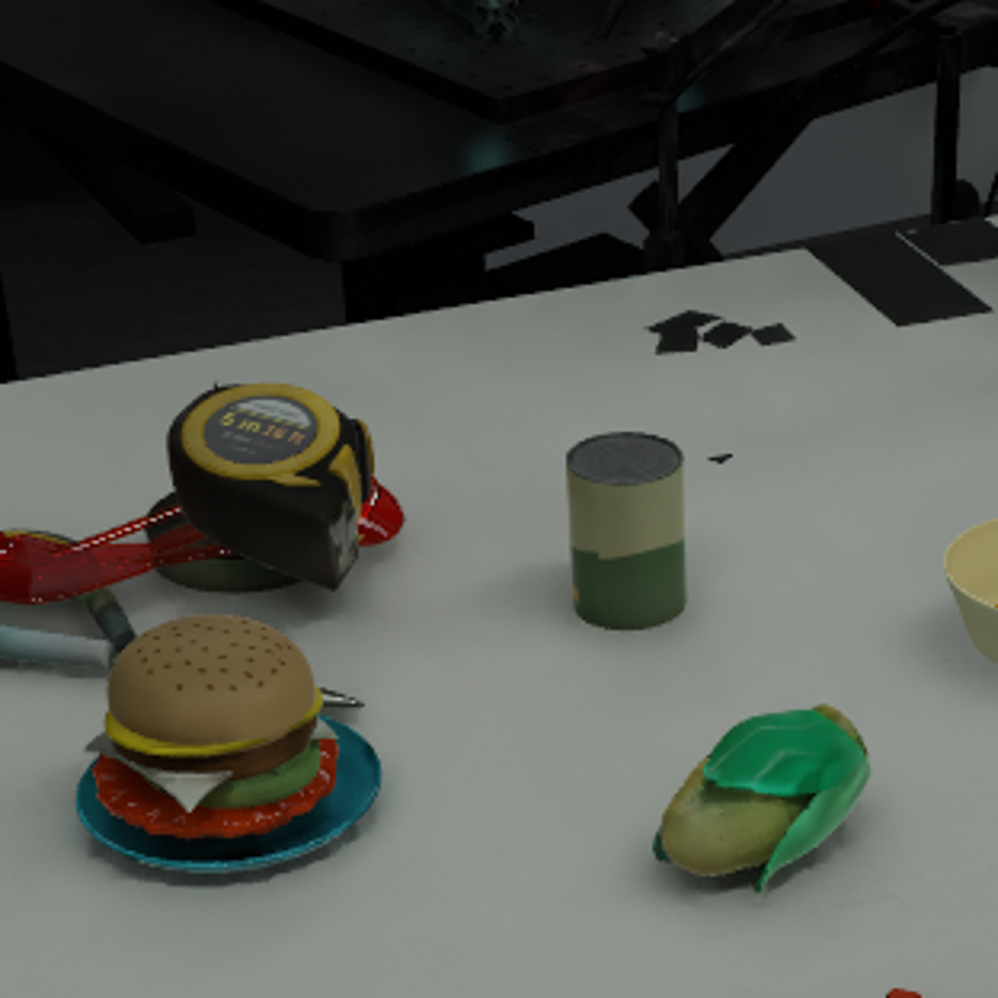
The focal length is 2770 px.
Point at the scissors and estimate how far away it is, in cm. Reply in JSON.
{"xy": [27, 644], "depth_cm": 100.3}
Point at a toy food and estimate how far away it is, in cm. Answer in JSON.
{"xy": [158, 817], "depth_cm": 89.7}
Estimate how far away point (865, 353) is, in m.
1.256
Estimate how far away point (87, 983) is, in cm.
85.2
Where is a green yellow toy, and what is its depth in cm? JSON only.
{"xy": [772, 807], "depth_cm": 88.6}
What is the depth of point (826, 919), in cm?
88.7
